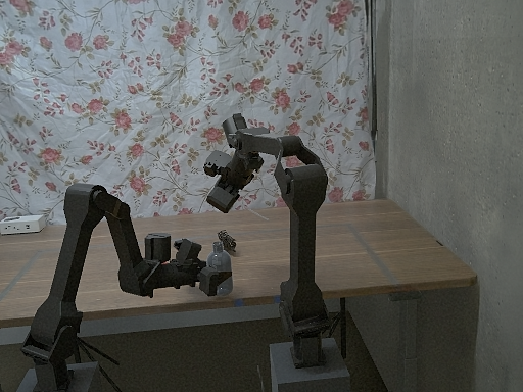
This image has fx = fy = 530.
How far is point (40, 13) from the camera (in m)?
1.855
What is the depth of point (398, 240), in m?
1.670
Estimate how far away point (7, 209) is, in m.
2.003
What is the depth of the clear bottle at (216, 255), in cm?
133.8
